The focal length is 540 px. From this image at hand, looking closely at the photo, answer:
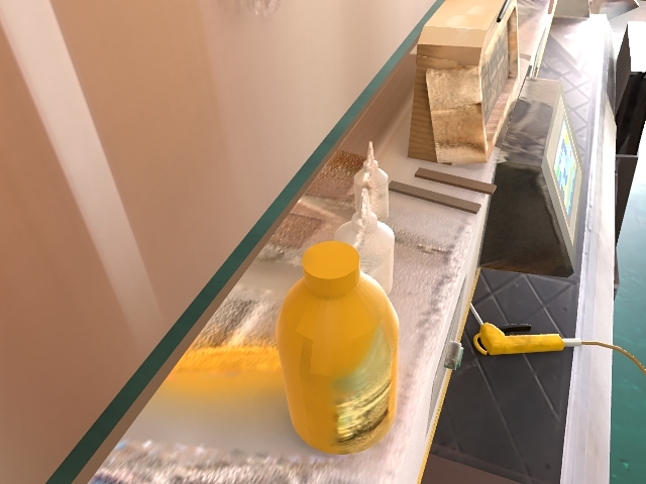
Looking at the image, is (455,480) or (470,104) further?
(455,480)

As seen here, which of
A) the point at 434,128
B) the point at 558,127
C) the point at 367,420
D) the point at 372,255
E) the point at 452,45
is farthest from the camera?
the point at 558,127

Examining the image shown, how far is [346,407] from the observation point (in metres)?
0.34

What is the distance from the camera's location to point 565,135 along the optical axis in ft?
2.73

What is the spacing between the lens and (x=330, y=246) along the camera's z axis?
32.3cm

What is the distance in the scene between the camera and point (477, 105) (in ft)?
2.02

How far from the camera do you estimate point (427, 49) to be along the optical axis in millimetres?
622

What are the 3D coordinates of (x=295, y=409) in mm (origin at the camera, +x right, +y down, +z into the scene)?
(-19, 116, 371)

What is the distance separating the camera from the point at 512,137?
2.384 feet

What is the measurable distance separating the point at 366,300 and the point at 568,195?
0.59 meters

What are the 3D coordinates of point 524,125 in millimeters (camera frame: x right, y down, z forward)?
(280, -162, 749)

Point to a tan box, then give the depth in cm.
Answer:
[474,96], 61.3 cm

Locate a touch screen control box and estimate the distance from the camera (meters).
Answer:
(524, 210), 0.716 meters

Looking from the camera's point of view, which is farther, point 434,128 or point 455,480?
point 455,480

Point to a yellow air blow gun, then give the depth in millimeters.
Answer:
(510, 343), 1007 millimeters

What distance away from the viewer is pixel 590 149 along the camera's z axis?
1591 mm

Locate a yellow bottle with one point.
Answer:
(318, 359)

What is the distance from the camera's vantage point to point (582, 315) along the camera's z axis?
111.2cm

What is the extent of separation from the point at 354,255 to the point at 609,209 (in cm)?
144.8

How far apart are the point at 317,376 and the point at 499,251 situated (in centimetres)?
52.2

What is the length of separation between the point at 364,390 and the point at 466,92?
0.41 meters
